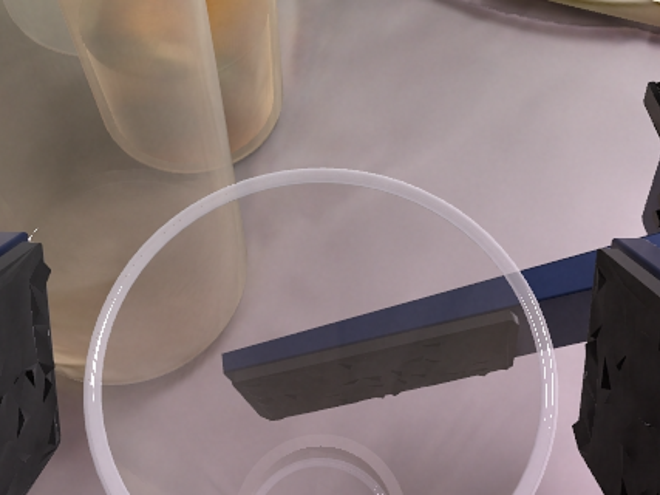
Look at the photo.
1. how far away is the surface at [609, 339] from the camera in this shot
roughly 8.1 centimeters
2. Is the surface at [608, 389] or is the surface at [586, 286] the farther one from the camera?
the surface at [586, 286]
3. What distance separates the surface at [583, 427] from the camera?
roughly 8.9 centimeters
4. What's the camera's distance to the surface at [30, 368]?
roughly 8.2 centimeters
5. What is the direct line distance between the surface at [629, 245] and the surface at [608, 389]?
roughly 1.6 centimeters
